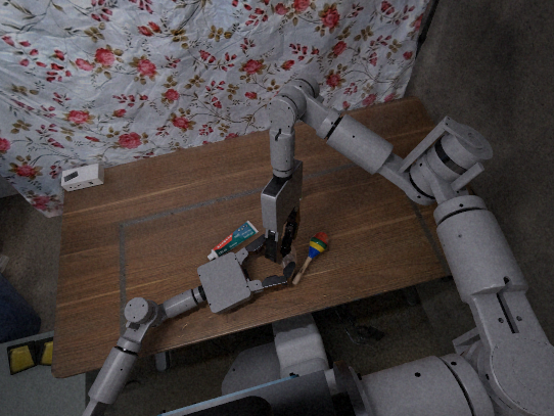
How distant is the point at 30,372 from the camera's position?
1.58 meters

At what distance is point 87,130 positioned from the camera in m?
1.17

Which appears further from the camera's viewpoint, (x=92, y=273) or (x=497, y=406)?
(x=92, y=273)

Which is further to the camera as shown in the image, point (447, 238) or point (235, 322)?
point (235, 322)

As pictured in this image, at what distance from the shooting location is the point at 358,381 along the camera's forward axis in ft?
1.53

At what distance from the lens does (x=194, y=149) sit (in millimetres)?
1346

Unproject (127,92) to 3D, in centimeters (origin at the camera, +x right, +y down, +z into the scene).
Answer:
(-48.5, -37.5, 108.4)

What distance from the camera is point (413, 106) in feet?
4.49

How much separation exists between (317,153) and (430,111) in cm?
50.5

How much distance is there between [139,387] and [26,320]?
71.4 cm

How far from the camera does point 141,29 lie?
3.070ft

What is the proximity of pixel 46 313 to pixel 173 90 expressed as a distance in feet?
5.47

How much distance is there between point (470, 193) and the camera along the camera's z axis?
1170 millimetres

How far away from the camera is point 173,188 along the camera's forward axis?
1.27 meters

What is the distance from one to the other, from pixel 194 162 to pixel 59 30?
22.60 inches

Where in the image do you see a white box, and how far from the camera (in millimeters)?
[81, 176], 1265 millimeters

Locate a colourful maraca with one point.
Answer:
[322, 241]

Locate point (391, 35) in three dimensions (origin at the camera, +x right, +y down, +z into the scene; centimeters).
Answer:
(39.4, -59.0, 112.3)

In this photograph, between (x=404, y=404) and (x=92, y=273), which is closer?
(x=404, y=404)
